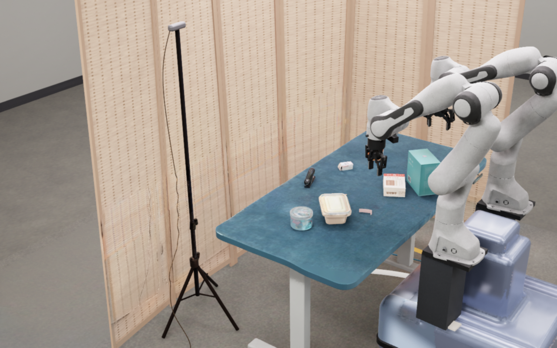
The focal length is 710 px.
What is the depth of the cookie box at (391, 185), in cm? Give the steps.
True size ~ 10.2 cm
Edge pixels: (383, 185), (405, 185)
Size in pixels = 405 - 383 = 22 px
Distance = focal length * true size / size in pixels = 710 * 10.2 / 22 = 329.2 cm
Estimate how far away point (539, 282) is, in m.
3.27
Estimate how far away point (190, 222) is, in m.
3.44
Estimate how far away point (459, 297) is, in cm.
298.5
